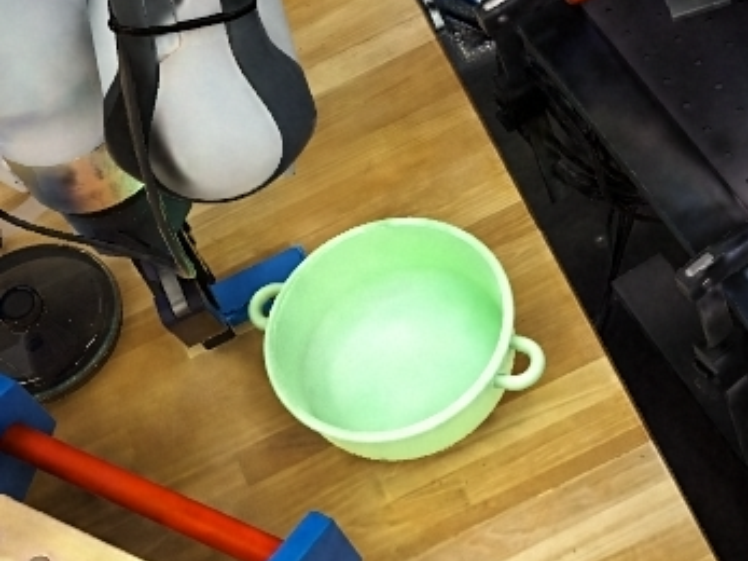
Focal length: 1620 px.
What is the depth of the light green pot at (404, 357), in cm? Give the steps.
True span: about 15.4 cm
Opposite edges: (278, 398), (508, 283)
Span in the image = sqrt((508 - 278)^2 + (398 - 283)^2) = 257 px
Distance = focal length * true span / span in the image = 1620 * 15.4 / 257 = 97.1 cm
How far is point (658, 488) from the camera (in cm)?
95.3
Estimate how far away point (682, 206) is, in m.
1.051
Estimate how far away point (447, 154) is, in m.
1.109
